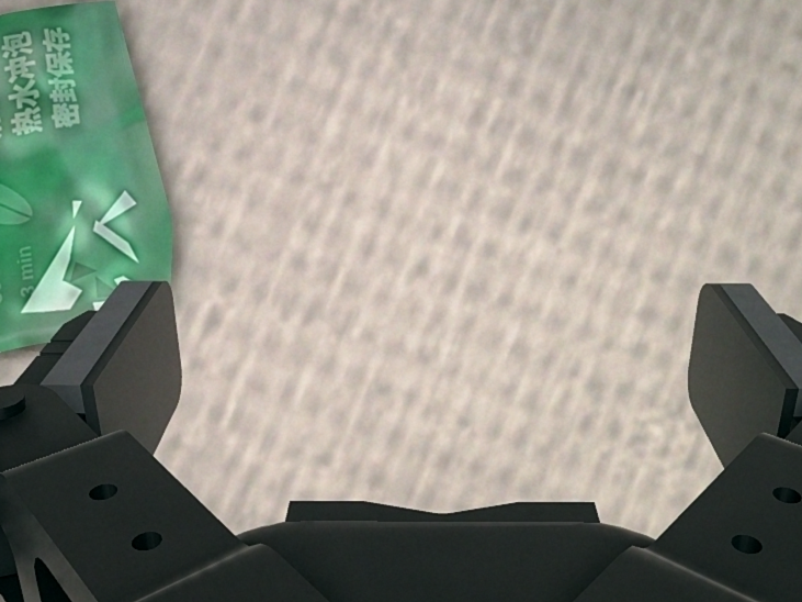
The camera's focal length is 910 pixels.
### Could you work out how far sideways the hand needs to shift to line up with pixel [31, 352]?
Left by 107 mm

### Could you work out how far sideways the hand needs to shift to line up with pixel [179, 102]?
Left by 68 mm

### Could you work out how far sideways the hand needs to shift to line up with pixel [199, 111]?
Left by 63 mm

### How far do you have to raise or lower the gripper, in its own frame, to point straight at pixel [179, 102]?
Up by 15 mm

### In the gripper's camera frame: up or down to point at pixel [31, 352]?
Down

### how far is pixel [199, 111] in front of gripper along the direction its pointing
107 mm

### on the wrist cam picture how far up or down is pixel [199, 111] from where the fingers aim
Up by 12 mm

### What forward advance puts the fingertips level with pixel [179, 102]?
108 mm

